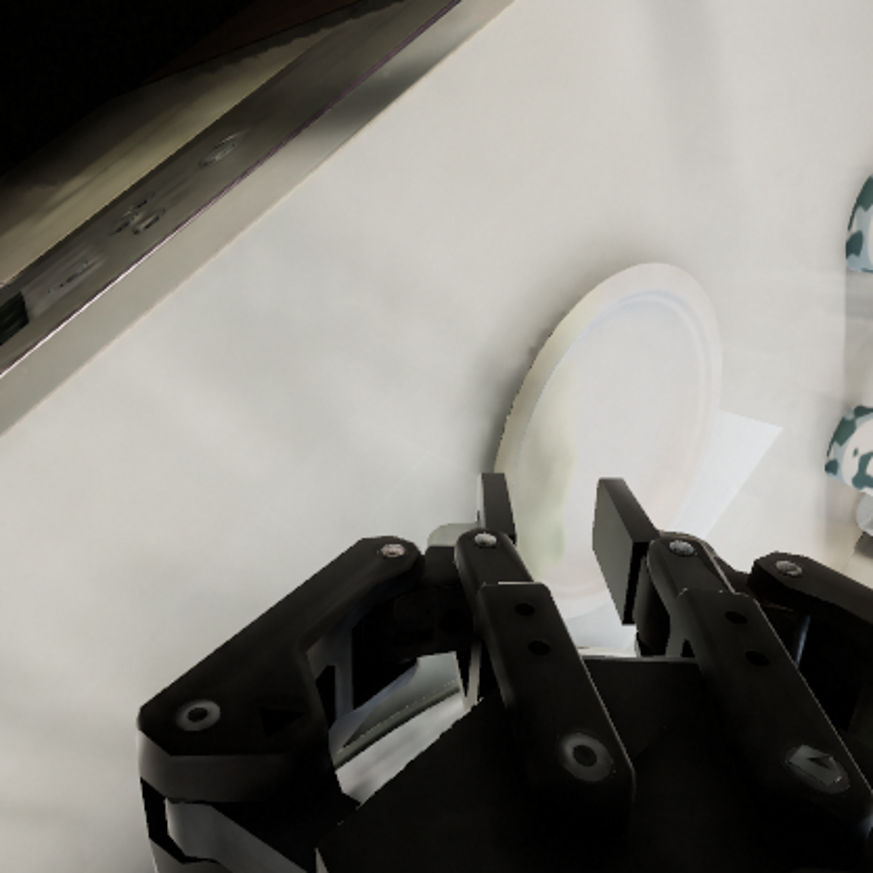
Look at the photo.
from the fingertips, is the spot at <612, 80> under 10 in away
Yes
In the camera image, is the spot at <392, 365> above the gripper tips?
Yes.
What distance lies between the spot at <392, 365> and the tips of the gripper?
That's about 61 mm.
